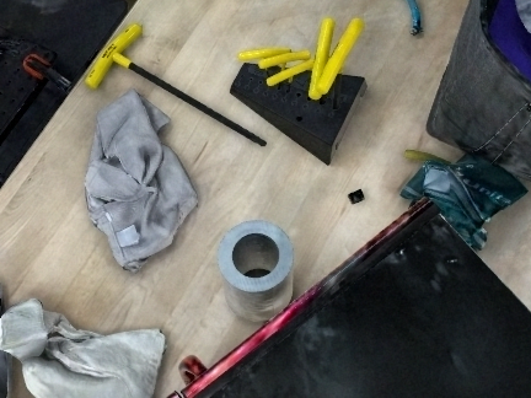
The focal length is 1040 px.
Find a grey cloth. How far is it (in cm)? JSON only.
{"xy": [134, 210], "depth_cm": 151.9}
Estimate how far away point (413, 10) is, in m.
1.722
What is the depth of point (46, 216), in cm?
153.2
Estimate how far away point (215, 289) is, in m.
1.514
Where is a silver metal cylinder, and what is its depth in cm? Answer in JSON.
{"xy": [259, 294], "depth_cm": 137.3}
